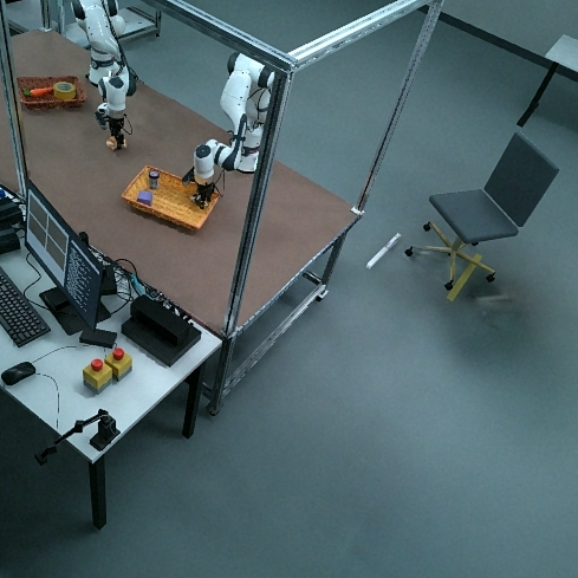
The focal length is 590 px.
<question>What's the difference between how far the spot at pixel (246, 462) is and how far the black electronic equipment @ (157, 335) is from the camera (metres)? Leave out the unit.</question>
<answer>0.57</answer>
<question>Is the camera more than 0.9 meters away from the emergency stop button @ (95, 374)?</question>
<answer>yep</answer>
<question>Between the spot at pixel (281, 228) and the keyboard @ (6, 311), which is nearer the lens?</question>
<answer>keyboard @ (6, 311)</answer>
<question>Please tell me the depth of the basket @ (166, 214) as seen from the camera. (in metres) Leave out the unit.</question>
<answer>2.69</answer>
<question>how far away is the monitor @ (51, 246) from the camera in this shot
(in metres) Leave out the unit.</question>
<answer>2.17</answer>
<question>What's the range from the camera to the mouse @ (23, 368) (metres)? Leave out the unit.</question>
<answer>2.06</answer>
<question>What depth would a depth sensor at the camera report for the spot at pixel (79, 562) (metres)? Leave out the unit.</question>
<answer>2.37</answer>
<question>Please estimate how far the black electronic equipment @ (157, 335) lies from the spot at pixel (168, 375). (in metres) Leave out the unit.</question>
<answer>0.16</answer>
